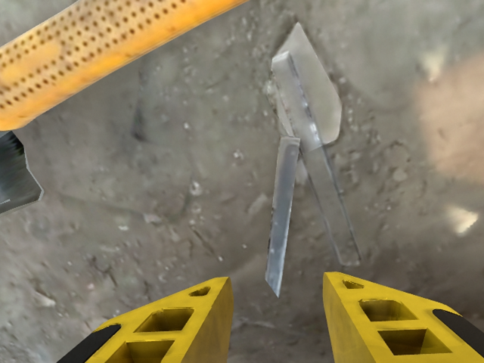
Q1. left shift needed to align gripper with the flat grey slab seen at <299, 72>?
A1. No

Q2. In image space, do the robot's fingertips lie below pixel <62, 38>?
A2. Yes.

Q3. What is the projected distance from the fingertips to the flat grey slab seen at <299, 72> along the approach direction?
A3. Close to 7.7 centimetres.

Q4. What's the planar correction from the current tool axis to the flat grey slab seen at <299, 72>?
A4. To center the flat grey slab seen at <299, 72> on the tool axis, the gripper moves 1.2 centimetres right and 6.8 centimetres up.

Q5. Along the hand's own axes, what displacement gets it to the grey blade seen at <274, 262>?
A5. The hand-frame displacement from the fingertips to the grey blade seen at <274, 262> is 0.1 centimetres left, 4.6 centimetres down and 6.5 centimetres forward.

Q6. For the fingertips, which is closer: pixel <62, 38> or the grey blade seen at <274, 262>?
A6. The grey blade seen at <274, 262> is the nearer one.

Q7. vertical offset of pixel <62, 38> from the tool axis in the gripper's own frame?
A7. In the gripper frame, the vertical correction needed to align with pixel <62, 38> is 8.2 centimetres up.

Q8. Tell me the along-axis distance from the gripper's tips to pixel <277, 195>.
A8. About 6.9 centimetres, forward only.

